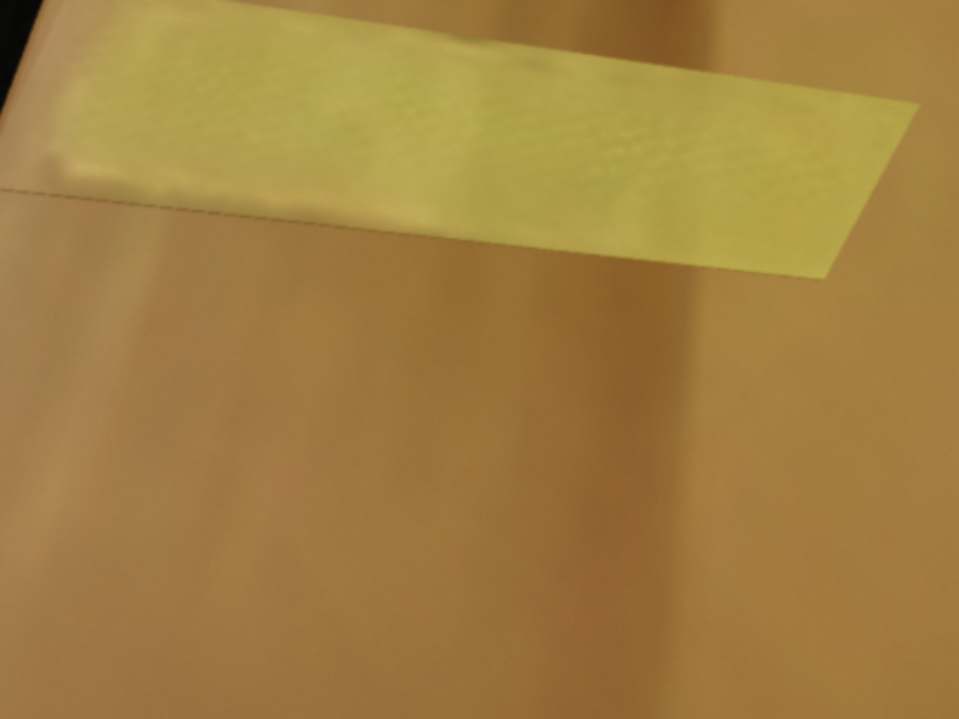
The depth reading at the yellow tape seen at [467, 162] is 0.152 m.
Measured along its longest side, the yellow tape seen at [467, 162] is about 0.088 m.
